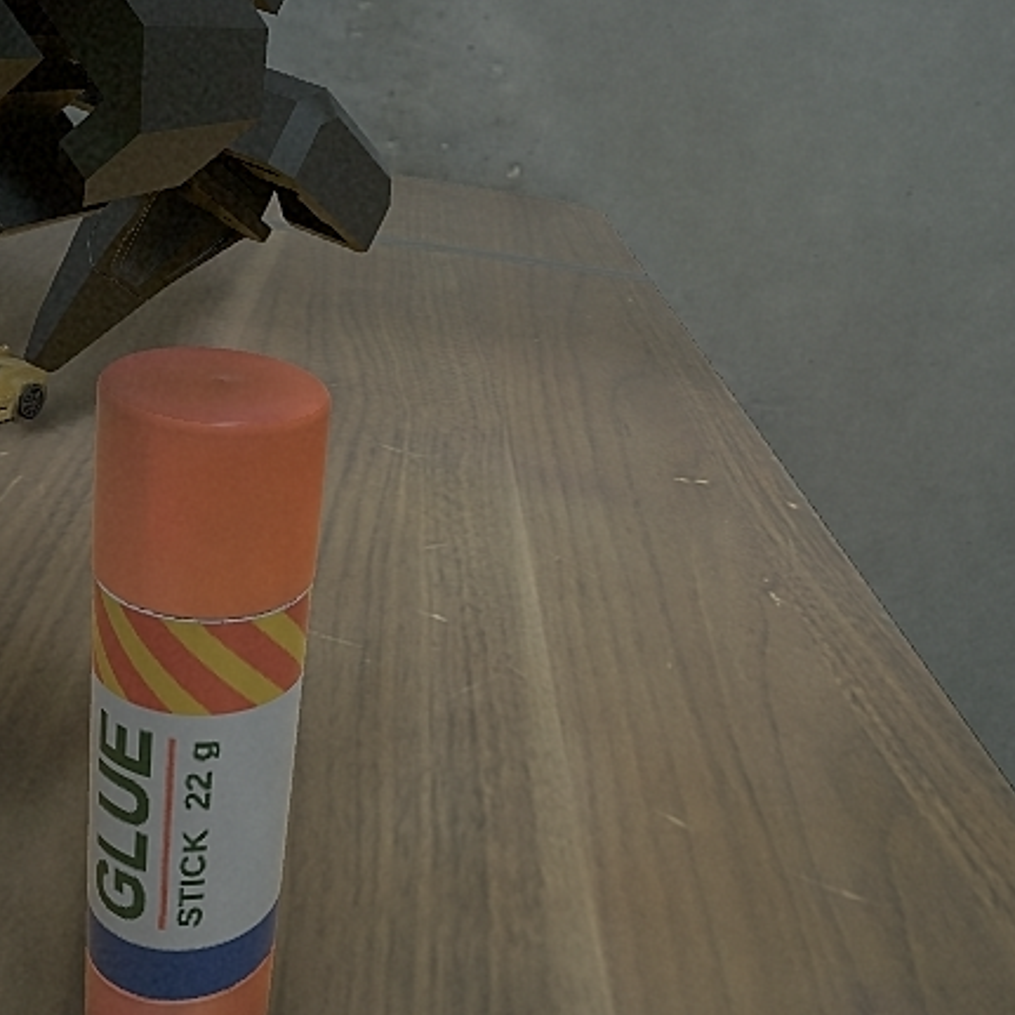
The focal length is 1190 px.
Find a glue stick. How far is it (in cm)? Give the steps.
Location: (217, 721)
Opposite edges: (89, 831), (284, 837)
Apparent size = √((284 - 89)² + (837 - 831)²) = 195 px
Physical size ≈ 2.5 cm
Distance = focal length · physical size / apparent size = 1190 · 2.5 / 195 = 15.3 cm
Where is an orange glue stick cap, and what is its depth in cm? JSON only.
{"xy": [175, 538], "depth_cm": 13.5}
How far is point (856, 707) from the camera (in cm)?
30.3
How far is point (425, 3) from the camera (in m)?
0.854
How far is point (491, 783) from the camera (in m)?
0.250
